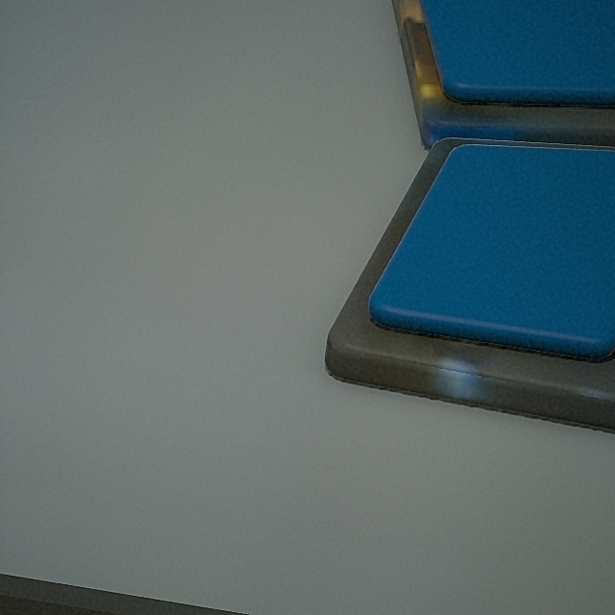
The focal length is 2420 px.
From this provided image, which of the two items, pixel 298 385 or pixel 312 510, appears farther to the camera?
pixel 298 385

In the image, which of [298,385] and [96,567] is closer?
[96,567]

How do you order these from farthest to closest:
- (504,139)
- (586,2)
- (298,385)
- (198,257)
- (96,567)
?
(586,2) > (504,139) > (198,257) > (298,385) > (96,567)

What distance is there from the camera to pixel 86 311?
0.765 metres

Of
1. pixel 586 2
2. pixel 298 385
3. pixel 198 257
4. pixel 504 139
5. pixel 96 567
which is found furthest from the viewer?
pixel 586 2

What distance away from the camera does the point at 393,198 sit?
0.833 metres

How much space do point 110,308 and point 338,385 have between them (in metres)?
0.079

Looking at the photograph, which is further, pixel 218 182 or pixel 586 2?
pixel 586 2

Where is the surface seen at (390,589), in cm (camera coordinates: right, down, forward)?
(2.3, 7.9, 67.7)

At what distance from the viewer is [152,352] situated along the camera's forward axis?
0.752 m

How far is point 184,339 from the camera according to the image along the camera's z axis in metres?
0.758

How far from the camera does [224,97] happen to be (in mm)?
874

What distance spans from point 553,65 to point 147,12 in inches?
6.24

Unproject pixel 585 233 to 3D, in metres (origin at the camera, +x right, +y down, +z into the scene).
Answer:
(0.091, -0.024, 0.787)

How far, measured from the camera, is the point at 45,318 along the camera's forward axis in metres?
0.760

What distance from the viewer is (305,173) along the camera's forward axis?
84.0 centimetres

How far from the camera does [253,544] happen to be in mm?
686

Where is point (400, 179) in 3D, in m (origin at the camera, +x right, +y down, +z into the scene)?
(0.032, -0.045, 0.842)

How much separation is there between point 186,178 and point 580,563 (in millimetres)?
217

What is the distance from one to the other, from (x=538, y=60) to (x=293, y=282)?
14.7cm

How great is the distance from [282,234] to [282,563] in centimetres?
16.0

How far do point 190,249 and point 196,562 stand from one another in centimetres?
15.0

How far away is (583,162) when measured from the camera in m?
0.821
